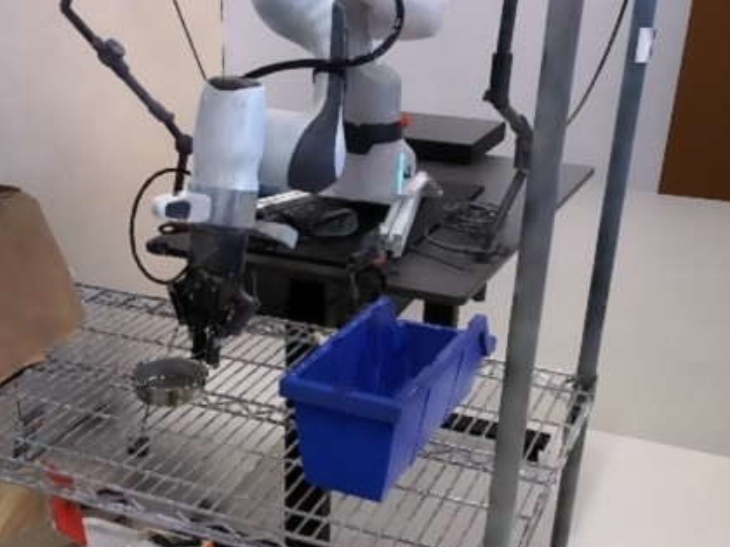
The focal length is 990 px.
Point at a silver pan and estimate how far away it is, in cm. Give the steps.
Location: (181, 384)
Edge pixels: (134, 383), (206, 379)
Size in pixels = √((206 - 134)² + (383 - 379)²) = 72 px
True size ≈ 9.0 cm
Distance from the camera = focal length · true size / size in pixels = 990 · 9.0 / 72 = 123.8 cm
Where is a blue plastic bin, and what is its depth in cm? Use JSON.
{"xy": [393, 405], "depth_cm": 98.7}
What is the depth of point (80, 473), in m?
2.52
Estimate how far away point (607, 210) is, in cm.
123.8
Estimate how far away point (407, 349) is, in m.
1.34
